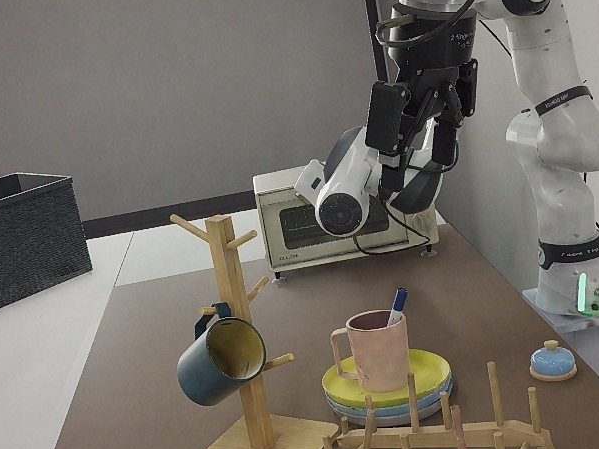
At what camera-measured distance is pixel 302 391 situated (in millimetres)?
1309

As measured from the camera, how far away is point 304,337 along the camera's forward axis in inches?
59.20

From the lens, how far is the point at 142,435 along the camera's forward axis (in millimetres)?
1261

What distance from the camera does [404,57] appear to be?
73.9cm

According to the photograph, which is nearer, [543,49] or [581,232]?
[543,49]

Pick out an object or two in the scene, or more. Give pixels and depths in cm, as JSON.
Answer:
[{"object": "light blue plate", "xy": [393, 411], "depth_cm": 114.7}, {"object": "pink mug", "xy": [390, 365], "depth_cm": 119.2}, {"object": "dark teal mug", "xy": [220, 367], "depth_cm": 111.0}, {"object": "wooden plate rack", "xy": [361, 438], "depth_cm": 109.4}]

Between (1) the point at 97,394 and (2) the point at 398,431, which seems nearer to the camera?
(2) the point at 398,431

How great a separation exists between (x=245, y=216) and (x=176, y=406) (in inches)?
42.60

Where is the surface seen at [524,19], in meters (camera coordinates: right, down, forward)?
(0.394, -0.359, 1.483)

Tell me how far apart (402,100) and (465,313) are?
83.0cm

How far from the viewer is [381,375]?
119.5cm

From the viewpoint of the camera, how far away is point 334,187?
4.359ft

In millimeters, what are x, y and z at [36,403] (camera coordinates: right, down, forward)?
(-442, 301, 1433)

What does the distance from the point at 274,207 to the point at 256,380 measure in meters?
0.67

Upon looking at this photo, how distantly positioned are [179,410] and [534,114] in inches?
34.23

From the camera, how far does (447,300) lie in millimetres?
1555

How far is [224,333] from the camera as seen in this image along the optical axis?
108.1 cm

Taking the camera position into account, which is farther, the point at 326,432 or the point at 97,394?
the point at 97,394
